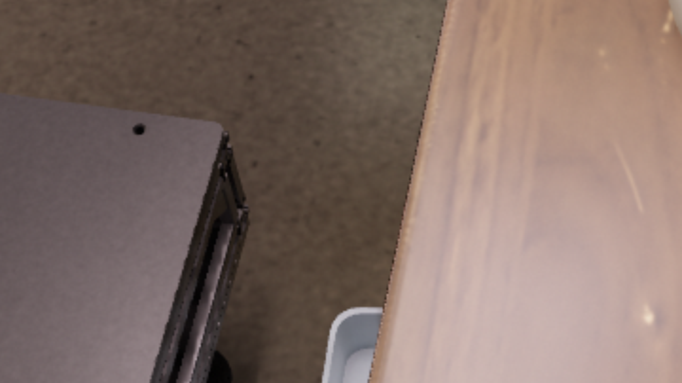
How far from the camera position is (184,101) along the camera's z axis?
1.442m

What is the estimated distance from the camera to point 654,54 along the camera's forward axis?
0.372 meters

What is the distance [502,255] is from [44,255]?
63.0 centimetres

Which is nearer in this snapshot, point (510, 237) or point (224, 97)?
point (510, 237)

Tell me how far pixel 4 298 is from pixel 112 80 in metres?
0.587

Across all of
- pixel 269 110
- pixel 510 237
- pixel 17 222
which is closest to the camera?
pixel 510 237

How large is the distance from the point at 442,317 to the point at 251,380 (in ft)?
3.130

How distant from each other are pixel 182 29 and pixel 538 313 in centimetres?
119.7

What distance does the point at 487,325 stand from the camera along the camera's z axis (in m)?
0.334

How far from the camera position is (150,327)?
889mm

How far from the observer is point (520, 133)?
0.362 m

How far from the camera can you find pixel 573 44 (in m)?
0.375

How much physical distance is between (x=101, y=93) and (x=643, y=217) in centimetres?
116.4

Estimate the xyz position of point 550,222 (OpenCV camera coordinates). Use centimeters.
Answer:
(5.4, 0.8, 34.7)

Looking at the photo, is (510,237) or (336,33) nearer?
(510,237)

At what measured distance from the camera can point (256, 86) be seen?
1445mm

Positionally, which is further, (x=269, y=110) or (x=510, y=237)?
(x=269, y=110)

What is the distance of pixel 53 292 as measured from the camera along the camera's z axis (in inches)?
35.75

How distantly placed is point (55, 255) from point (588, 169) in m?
0.627

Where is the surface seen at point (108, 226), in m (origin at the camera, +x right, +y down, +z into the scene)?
(-0.159, 0.024, 0.931)

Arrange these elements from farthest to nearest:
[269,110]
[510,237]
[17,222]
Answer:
[269,110] > [17,222] > [510,237]

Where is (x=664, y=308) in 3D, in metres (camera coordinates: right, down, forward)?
(0.080, 0.029, 0.333)

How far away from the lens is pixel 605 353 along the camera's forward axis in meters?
0.328
